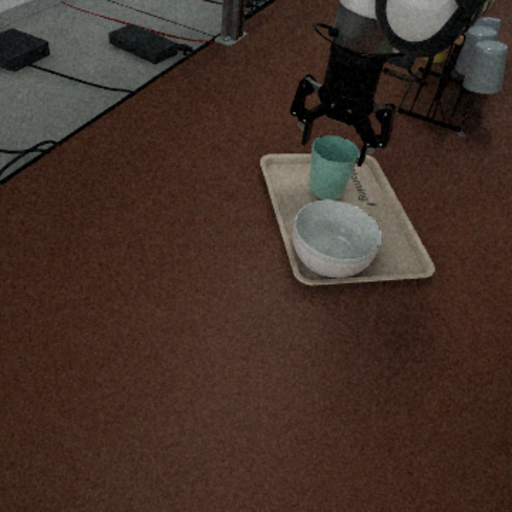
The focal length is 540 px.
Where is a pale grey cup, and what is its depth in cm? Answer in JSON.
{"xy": [491, 78], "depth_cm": 102.1}
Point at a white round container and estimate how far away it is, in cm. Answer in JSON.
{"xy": [337, 252], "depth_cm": 76.4}
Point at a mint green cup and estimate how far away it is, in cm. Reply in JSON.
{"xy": [326, 155], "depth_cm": 87.6}
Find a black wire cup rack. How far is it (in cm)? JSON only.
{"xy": [444, 74], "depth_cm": 104.1}
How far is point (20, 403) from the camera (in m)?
0.560
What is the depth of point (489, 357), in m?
0.696
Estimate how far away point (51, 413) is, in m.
0.557
